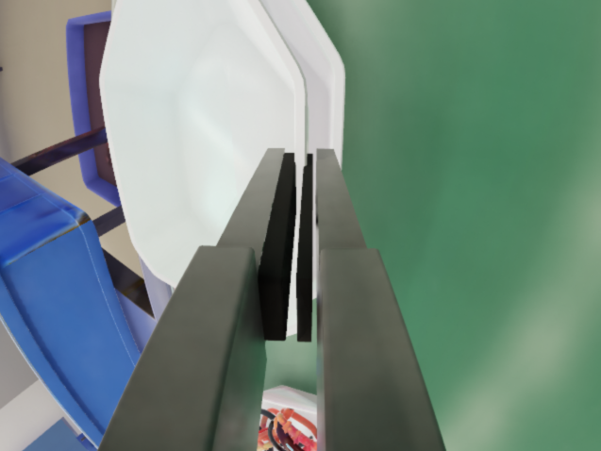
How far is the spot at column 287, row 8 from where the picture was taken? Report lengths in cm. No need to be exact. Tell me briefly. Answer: 8 centimetres from the camera.
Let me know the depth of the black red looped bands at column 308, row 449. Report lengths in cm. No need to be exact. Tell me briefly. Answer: It's roughly 17 centimetres from the lens.
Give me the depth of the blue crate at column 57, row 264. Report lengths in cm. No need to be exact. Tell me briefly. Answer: Around 24 centimetres.
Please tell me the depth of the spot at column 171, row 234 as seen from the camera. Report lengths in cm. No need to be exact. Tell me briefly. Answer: Approximately 14 centimetres.
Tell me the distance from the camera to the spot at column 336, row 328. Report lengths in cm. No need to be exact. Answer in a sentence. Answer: The camera is 3 centimetres from the spot at column 336, row 328.
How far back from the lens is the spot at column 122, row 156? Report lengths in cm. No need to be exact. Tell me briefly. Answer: Estimated at 11 centimetres.
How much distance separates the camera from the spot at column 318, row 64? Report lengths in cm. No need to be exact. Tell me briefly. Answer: About 10 centimetres.
